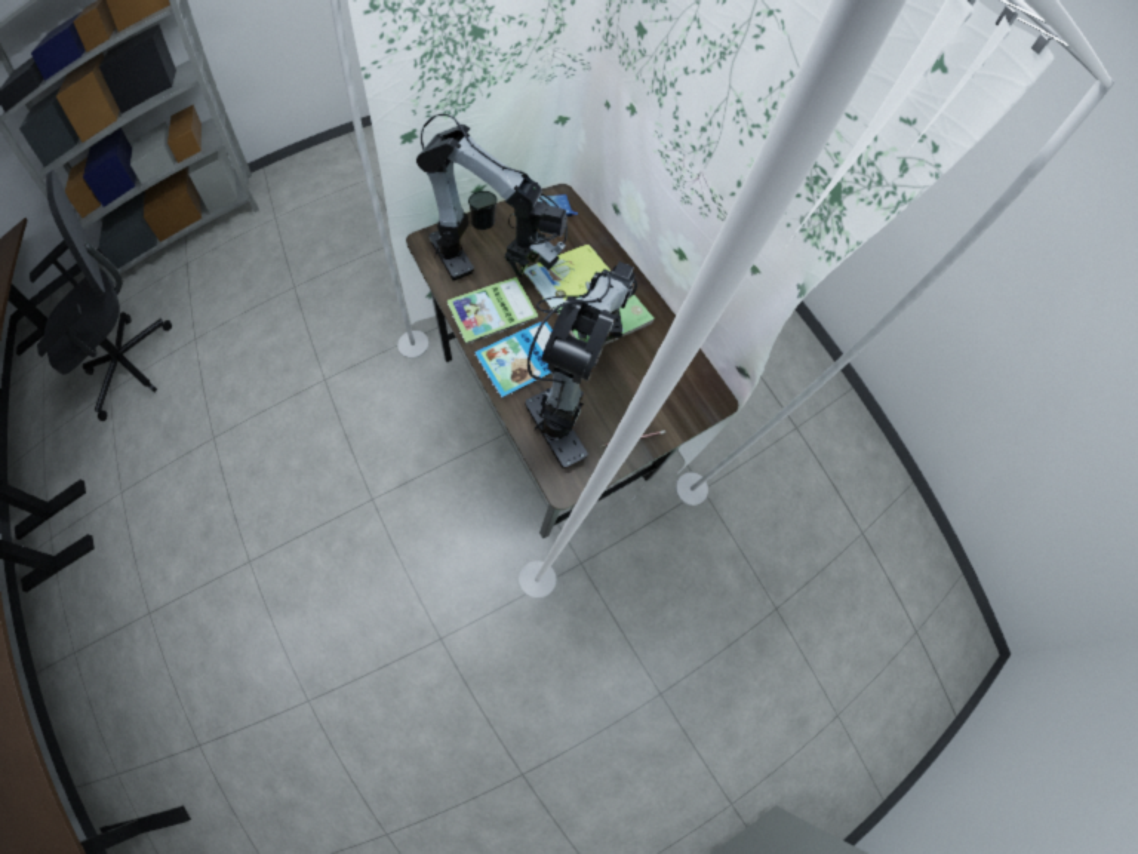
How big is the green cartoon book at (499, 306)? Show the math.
Physical span ≈ 21.4 cm
Edges: (456, 322), (527, 297)
Span in the image = √((527 − 456)² + (322 − 297)²) = 75 px
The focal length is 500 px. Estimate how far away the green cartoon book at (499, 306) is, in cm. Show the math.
Depth = focal length × physical span / span in the image = 500 × 21.4 / 75 = 142.7 cm
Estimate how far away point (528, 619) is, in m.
1.753
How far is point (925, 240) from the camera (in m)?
1.596
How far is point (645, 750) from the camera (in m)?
1.597
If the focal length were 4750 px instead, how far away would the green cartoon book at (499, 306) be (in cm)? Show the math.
Depth = focal length × physical span / span in the image = 4750 × 21.4 / 75 = 1355.3 cm
